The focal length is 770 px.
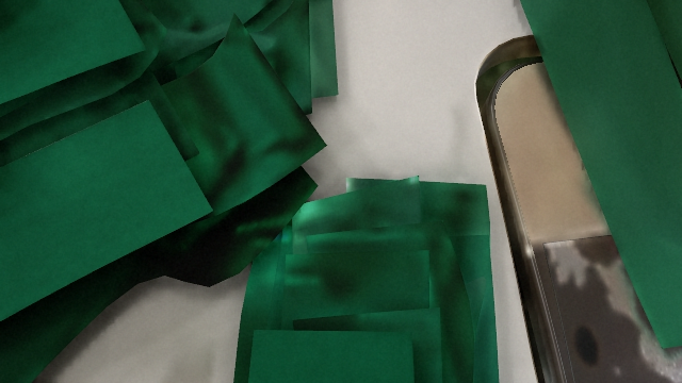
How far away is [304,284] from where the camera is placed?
0.692ft

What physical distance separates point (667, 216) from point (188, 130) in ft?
0.48

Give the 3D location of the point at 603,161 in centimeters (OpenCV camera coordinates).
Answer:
(8.1, -0.9, 23.8)

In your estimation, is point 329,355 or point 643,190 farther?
point 643,190

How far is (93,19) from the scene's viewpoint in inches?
8.06

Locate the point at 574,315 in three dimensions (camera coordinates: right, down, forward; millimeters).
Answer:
(68, 36, 222)

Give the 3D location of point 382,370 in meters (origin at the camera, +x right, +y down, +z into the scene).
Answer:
(0.010, 0.045, 0.193)

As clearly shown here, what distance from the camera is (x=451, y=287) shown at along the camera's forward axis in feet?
0.69

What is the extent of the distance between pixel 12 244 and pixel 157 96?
0.06 meters

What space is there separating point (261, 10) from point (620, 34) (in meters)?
0.12

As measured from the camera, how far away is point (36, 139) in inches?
8.10

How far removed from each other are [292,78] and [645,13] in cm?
12.0

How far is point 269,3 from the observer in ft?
0.81

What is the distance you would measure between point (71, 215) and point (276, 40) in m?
0.09

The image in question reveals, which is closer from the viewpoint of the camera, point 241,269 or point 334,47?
point 241,269

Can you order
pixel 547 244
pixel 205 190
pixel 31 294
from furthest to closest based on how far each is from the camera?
pixel 547 244, pixel 205 190, pixel 31 294

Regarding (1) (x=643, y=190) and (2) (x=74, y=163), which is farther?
(1) (x=643, y=190)

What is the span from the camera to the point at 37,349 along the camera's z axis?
0.20 metres

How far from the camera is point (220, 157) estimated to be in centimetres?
21.1

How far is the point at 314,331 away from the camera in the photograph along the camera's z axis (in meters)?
0.20

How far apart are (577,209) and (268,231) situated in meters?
0.10

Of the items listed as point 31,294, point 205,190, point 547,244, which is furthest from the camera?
point 547,244

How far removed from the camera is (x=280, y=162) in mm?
212
